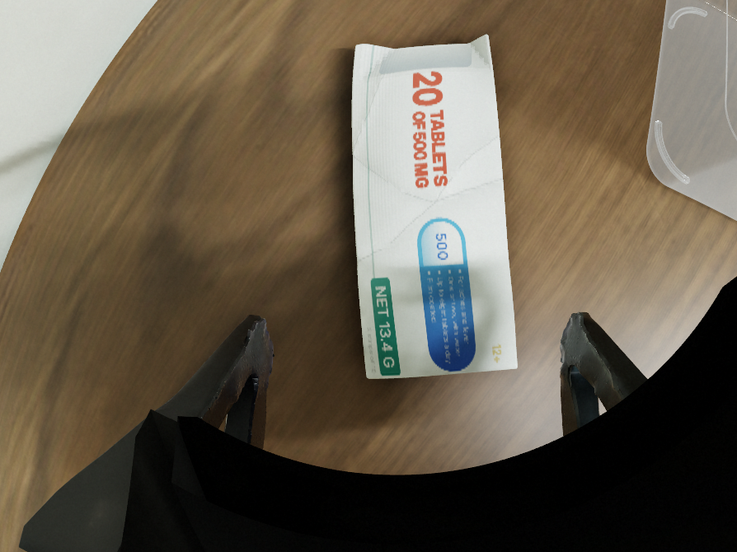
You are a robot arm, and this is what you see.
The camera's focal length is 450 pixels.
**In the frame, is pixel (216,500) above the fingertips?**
no

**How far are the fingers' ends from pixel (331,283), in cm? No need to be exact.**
about 7 centimeters

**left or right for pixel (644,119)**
right

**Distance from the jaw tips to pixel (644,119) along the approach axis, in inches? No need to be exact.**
about 4 inches

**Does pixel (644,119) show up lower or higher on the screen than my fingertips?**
higher

